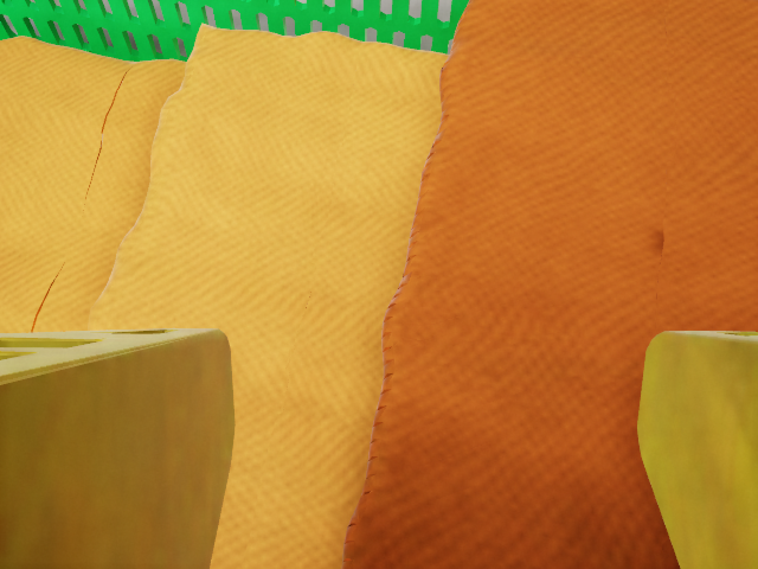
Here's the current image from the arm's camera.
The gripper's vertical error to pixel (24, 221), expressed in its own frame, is 10 mm down.
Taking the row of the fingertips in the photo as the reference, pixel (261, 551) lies below it.
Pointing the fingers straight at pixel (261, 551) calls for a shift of 27 mm left and 49 mm down.
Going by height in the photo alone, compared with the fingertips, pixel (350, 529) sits lower.
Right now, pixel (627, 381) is 42 mm from the gripper tips.
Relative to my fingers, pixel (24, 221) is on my left.
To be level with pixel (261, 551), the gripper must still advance 31 mm.
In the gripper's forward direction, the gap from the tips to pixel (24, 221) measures 102 mm.
